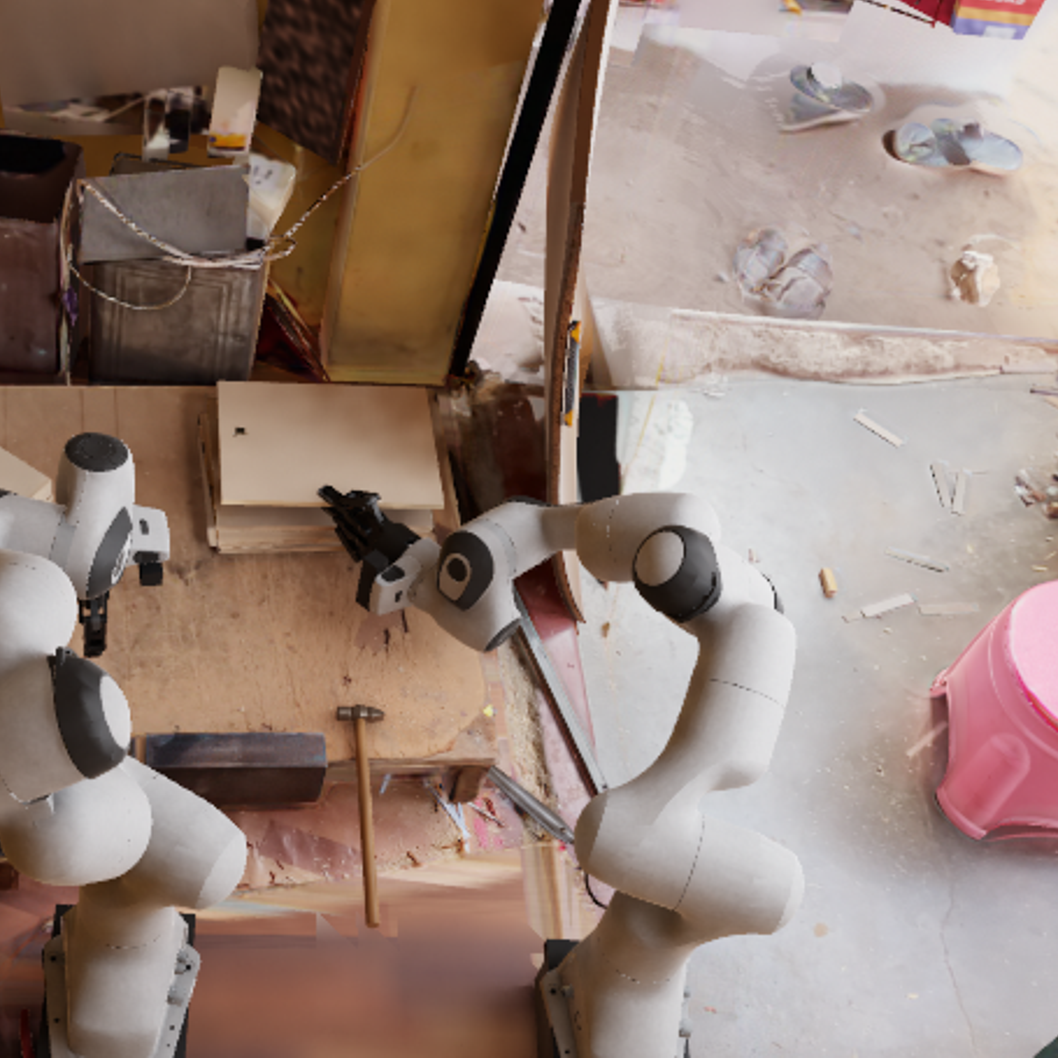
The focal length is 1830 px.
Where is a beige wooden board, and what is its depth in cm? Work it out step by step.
Pixel: (331, 433)
Edges: (219, 442), (434, 447)
Size in the image = √((434 − 219)² + (447 − 442)²) = 215 px
Physical size ≈ 31.7 cm
Depth = focal length × physical size / size in the image = 1830 × 31.7 / 215 = 269.8 cm
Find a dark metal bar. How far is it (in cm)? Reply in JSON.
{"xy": [277, 768], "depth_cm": 241.1}
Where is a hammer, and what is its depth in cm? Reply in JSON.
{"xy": [366, 821], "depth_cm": 237.2}
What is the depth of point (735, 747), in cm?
200.4
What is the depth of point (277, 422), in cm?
270.6
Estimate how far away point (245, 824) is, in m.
2.497
